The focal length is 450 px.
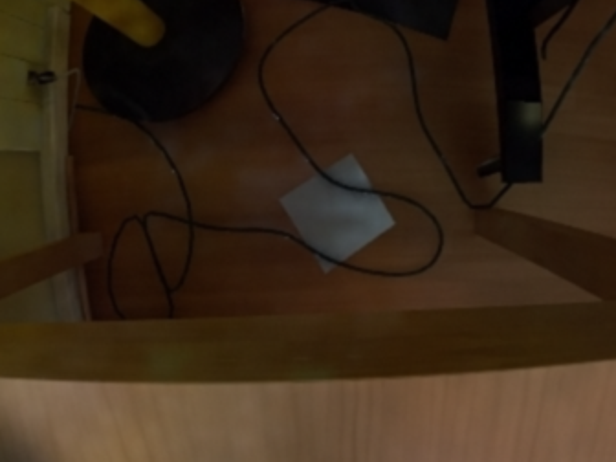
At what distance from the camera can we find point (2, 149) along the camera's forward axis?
0.684 meters

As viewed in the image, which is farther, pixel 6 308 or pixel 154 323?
pixel 6 308

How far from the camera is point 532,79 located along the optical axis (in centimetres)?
65.5

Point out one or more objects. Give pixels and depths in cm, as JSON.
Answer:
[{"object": "yellow barrier post", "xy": [169, 74], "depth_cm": 79.2}, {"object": "napkin", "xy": [330, 231], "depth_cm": 86.6}]

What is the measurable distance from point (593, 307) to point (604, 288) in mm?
217

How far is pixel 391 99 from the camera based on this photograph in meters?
0.829

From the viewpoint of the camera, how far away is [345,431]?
12.1 centimetres

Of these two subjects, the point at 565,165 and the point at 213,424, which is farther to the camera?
the point at 565,165

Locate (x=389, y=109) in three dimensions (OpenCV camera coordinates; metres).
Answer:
(0.151, -0.237, 0.832)

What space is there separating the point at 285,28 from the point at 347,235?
1.413ft

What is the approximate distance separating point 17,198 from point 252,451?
834 millimetres

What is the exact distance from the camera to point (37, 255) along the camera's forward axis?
67.1 cm

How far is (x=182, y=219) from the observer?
0.873 meters

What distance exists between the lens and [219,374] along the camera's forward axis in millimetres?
127

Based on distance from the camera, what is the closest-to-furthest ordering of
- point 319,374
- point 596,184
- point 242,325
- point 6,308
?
point 319,374, point 242,325, point 6,308, point 596,184

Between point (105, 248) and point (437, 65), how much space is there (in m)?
0.774

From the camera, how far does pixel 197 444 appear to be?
125 millimetres

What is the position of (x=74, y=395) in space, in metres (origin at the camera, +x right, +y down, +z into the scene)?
(-0.078, 0.050, 0.126)
